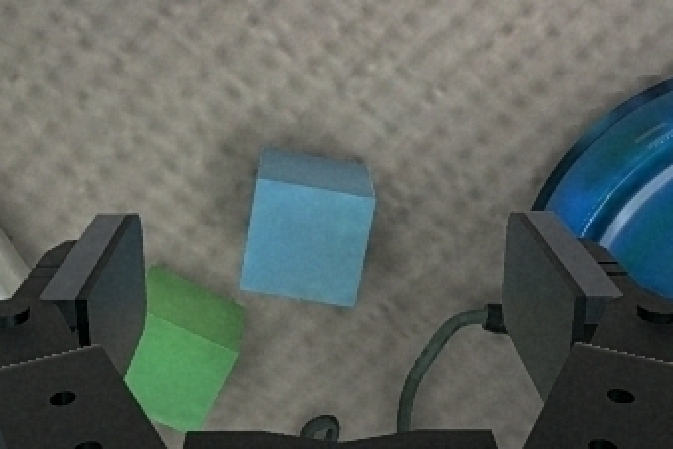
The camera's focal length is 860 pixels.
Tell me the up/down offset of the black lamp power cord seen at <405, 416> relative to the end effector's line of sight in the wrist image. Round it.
down 10 cm

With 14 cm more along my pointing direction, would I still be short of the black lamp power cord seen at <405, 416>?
no

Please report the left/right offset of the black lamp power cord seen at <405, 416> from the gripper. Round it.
right 3 cm

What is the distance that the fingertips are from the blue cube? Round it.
approximately 10 cm

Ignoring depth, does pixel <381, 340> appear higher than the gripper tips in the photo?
no

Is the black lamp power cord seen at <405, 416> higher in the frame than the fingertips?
no

